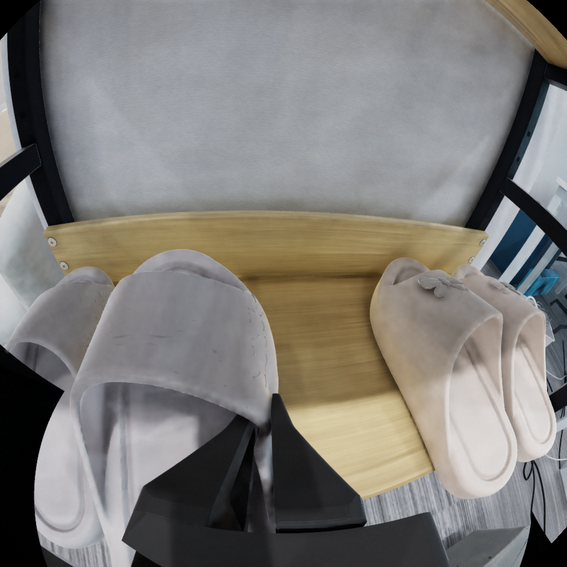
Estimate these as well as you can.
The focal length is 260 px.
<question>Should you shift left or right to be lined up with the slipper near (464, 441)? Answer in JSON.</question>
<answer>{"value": "right"}</answer>
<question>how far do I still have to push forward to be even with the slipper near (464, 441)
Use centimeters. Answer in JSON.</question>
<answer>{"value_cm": 0.8}</answer>
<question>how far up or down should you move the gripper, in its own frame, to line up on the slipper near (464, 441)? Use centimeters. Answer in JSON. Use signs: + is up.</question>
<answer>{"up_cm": -7.8}</answer>
